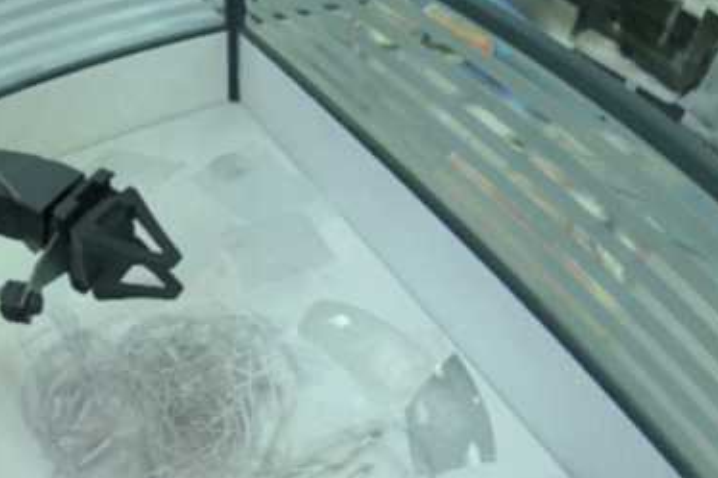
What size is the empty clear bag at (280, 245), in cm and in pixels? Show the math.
Physical span ~ 11.4 cm
Edges: (232, 261), (320, 233)
Span in pixels = sqrt((320 - 232)**2 + (261 - 233)**2) = 92 px
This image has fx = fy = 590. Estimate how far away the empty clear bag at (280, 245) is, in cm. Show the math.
Depth = focal length * physical span / span in pixels = 590 * 11.4 / 92 = 73.1 cm
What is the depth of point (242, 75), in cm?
82.4
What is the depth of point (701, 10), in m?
1.477
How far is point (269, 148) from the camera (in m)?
0.808
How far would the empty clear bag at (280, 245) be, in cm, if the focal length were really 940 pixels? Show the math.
Depth = focal length * physical span / span in pixels = 940 * 11.4 / 92 = 116.5 cm
